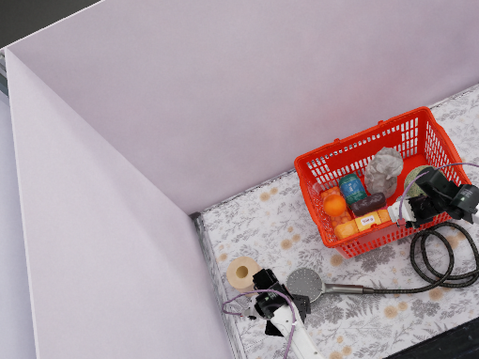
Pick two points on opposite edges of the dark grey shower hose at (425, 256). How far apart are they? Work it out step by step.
Real size ≈ 19.5 cm
Edge pixels: (422, 230), (429, 290)
Size in pixels = √((429 - 422)² + (290 - 230)²) = 60 px
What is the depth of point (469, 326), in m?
1.516
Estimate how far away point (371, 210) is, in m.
1.656
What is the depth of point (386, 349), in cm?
154.1
